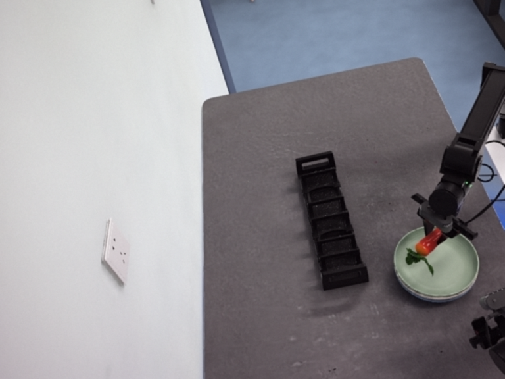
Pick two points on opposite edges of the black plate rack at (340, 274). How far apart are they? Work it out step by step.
Physical size ≈ 11.8 cm
Opposite edges: (309, 225), (349, 216)
Size in the image = √((349 − 309)² + (225 − 216)²) = 41 px
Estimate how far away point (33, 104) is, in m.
0.713
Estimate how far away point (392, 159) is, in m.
1.580
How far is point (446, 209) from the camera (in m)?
1.100
